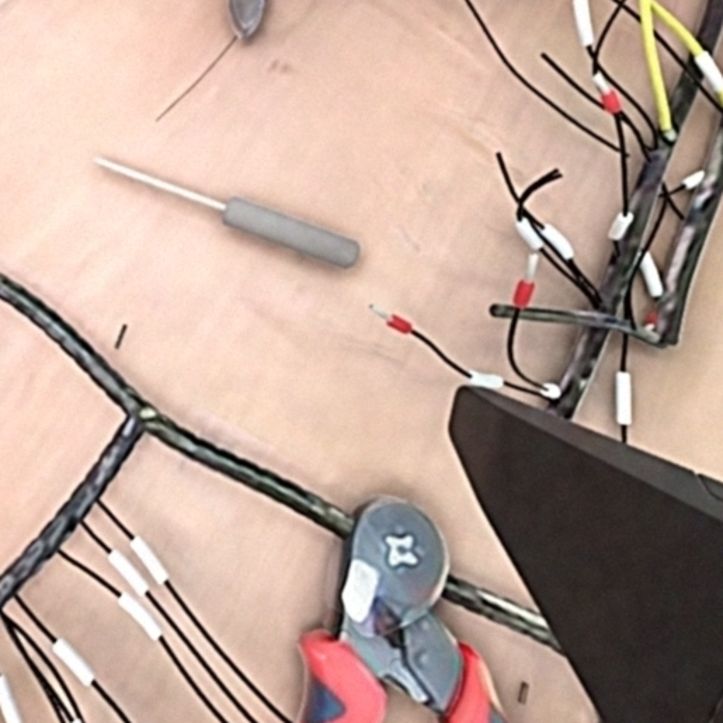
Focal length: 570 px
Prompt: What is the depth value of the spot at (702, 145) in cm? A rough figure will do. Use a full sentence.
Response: The distance from the camera to the spot at (702, 145) is 41 cm.

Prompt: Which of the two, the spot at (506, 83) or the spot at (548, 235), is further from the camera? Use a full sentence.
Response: Between the spot at (506, 83) and the spot at (548, 235), the one lying at greater depth is the spot at (506, 83).

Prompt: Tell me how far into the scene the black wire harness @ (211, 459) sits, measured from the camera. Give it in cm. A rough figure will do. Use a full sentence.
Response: Seen from the camera, the black wire harness @ (211, 459) lies at a depth of 27 cm.

